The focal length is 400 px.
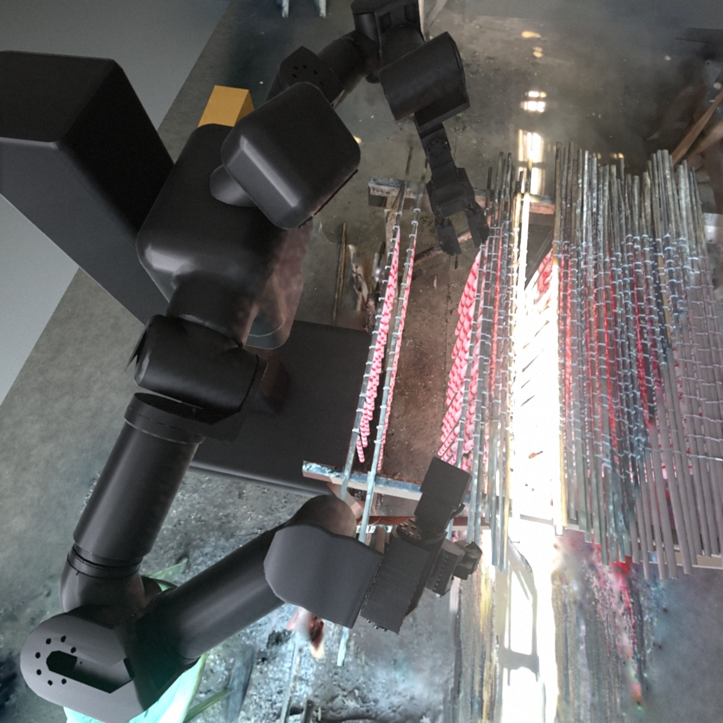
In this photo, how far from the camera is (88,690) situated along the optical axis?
0.37 meters

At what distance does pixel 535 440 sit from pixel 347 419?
56.4 centimetres

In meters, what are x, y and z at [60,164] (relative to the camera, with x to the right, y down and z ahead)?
(-0.325, -0.212, 0.432)

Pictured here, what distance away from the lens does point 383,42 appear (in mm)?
733

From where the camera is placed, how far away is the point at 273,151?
39.5 centimetres

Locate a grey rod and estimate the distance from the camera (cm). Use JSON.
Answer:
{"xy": [456, 374], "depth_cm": 104.5}

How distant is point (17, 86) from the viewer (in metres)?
0.45

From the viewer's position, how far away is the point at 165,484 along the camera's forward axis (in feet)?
1.47

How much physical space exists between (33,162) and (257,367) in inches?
12.86

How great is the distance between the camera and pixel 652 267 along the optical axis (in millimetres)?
958

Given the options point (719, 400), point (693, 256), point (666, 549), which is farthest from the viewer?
point (693, 256)

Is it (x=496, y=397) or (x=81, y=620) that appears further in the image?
(x=496, y=397)

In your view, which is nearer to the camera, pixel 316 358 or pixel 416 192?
pixel 416 192

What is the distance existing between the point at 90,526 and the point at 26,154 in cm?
40.3

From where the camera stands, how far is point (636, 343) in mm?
887

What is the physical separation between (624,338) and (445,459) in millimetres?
486

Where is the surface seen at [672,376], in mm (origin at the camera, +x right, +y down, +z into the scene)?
(663, 32, 854)

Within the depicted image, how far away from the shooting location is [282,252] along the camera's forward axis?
0.53 m
